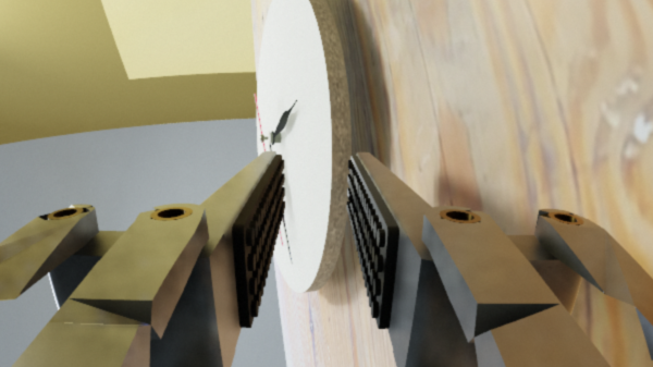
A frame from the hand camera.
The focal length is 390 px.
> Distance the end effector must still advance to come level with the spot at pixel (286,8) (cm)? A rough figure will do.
11 cm
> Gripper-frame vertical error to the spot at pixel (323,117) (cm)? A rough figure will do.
2 cm up
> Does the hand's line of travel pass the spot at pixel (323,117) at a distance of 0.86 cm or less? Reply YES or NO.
NO
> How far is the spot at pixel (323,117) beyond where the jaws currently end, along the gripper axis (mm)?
44 mm
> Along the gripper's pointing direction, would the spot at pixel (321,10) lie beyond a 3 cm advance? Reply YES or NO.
YES
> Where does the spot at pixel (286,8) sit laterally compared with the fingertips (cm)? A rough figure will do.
2 cm left
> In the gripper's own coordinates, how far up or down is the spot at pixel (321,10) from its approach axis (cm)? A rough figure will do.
7 cm up
